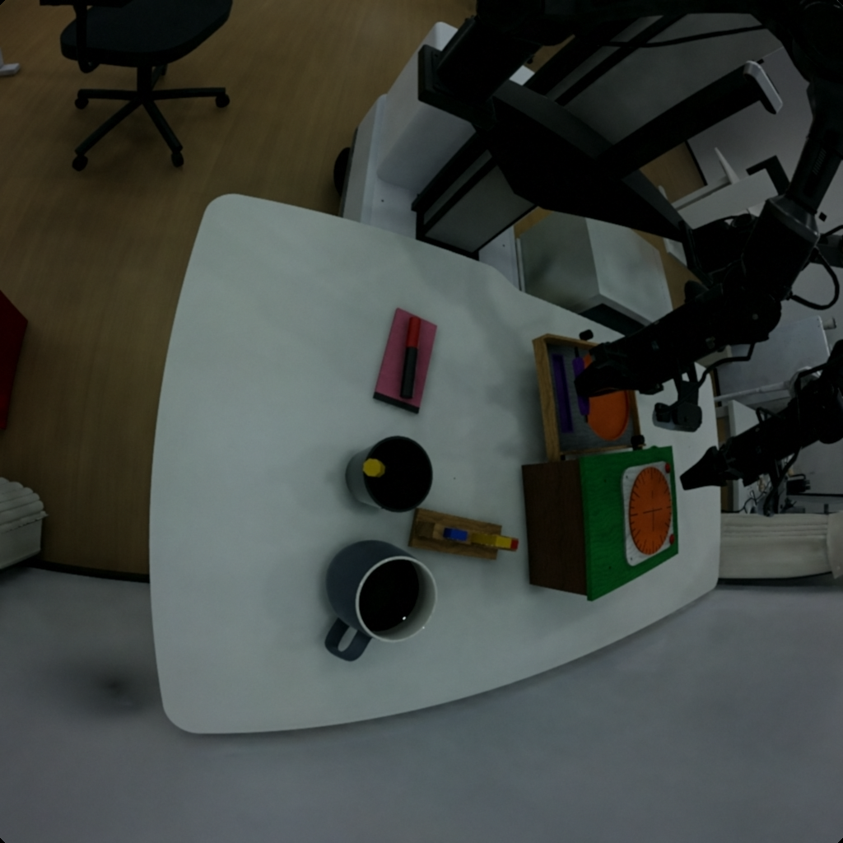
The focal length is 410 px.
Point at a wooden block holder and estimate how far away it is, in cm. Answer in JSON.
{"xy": [480, 535], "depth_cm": 41.0}
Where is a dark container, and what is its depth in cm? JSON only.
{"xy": [412, 463], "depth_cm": 40.5}
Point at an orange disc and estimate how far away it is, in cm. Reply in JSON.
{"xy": [642, 518], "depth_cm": 46.7}
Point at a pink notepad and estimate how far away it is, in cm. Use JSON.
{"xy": [391, 358], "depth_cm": 45.5}
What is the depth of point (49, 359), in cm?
78.9
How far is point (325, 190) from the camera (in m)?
1.28
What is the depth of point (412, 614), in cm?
36.8
